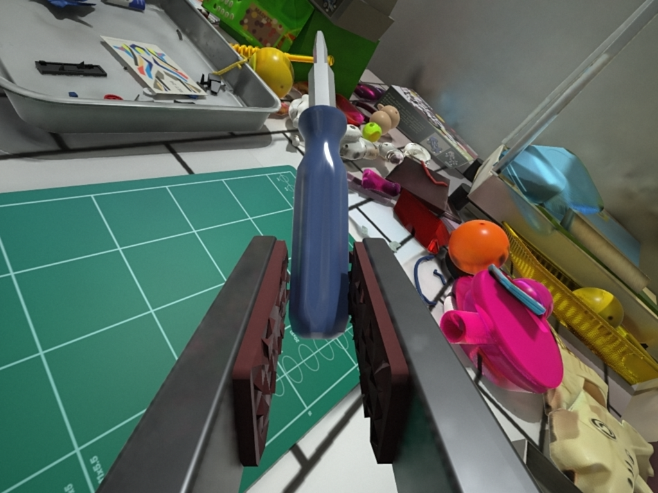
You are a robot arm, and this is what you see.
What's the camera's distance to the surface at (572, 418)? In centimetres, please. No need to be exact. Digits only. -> 24
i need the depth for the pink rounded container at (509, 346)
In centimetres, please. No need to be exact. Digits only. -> 26
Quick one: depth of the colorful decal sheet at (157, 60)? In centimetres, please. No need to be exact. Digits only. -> 35
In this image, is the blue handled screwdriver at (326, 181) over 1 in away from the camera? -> yes
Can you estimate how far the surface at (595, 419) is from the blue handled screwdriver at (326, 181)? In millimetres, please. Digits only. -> 315
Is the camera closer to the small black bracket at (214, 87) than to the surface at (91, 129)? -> no
